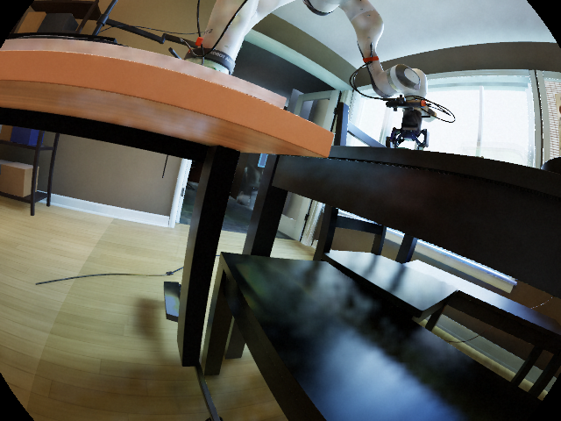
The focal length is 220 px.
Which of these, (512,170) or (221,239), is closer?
(512,170)

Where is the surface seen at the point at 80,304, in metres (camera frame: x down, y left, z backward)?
(0.376, 0.800, -0.578)

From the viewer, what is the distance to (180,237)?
67.55 inches

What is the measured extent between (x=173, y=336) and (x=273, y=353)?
647 mm

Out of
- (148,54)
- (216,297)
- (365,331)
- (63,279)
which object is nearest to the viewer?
(148,54)

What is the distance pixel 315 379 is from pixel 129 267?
46.42 inches

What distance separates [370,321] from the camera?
1.244 ft

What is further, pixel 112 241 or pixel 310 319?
pixel 112 241

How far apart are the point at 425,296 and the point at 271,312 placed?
0.464 m

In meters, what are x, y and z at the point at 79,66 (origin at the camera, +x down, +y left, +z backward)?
(-0.109, 0.153, -0.093)

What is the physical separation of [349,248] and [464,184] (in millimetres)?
2103

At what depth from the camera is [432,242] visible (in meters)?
0.211

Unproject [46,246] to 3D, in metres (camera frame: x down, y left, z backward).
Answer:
(0.202, 1.334, -0.751)

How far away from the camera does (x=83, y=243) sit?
0.993 metres

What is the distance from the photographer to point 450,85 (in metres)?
1.403

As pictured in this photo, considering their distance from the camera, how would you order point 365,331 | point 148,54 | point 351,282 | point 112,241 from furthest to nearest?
point 112,241, point 351,282, point 365,331, point 148,54

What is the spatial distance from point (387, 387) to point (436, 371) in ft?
0.387

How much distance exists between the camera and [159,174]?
5.641 feet

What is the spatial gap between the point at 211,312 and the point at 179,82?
56.4cm

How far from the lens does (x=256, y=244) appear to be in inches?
23.94

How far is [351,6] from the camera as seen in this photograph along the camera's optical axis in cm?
49.5

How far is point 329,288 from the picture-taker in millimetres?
499

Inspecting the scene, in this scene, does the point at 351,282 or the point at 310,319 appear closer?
the point at 310,319
